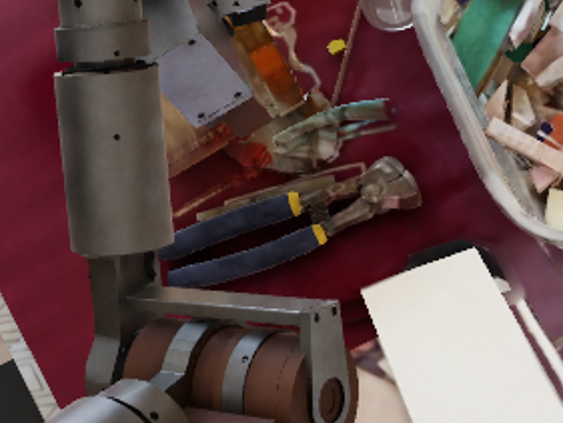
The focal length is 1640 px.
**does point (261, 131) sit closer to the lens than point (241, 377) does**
No.

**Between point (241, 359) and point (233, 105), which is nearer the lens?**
point (241, 359)

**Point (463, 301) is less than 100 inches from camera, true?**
Yes.

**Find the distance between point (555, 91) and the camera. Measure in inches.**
50.4

